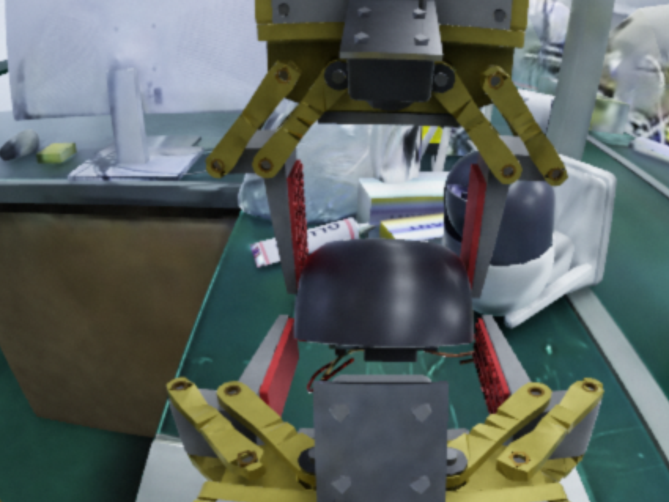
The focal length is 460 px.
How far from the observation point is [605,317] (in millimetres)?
446

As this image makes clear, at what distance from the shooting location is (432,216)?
569 millimetres

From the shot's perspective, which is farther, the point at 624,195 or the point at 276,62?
the point at 624,195

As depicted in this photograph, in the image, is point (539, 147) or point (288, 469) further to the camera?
point (539, 147)

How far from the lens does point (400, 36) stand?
115 mm

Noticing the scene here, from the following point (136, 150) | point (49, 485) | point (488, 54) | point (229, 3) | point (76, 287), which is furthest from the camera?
point (49, 485)

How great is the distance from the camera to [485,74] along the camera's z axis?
0.474ft

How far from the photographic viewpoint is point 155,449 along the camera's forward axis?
0.30 metres

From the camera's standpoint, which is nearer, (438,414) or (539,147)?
(438,414)

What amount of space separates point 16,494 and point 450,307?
4.310ft

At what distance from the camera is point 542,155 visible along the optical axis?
0.520 feet

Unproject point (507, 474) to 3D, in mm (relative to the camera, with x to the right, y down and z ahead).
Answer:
(45, 60, 107)

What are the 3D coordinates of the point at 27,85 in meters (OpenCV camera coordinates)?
(-0.625, -0.320, 0.743)

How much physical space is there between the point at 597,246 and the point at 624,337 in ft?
0.35

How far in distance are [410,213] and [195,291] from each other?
1.631ft

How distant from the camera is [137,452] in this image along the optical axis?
1090 mm

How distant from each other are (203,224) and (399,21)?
73.3 cm

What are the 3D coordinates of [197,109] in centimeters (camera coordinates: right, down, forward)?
(-25.3, -25.4, 78.7)

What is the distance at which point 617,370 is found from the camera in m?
0.37

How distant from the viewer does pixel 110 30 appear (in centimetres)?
70.1

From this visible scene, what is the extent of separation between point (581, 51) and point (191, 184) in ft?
1.99

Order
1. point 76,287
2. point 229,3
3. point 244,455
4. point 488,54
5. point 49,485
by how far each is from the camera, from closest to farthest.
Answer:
point 244,455
point 488,54
point 229,3
point 76,287
point 49,485

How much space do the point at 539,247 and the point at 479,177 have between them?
0.24 m
